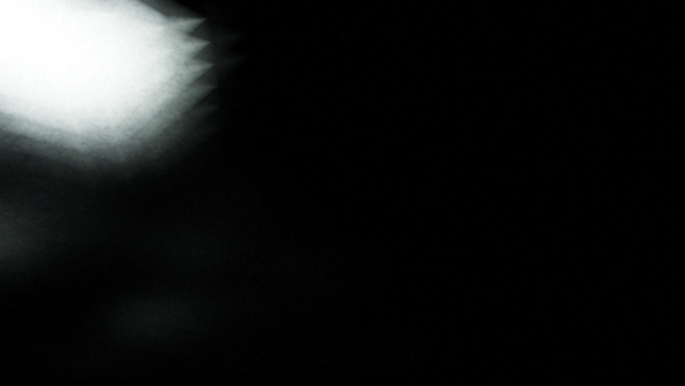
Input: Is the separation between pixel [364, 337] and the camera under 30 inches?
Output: No
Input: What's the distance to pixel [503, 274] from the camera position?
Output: Roughly 45 inches
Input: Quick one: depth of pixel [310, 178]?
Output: Roughly 40 inches
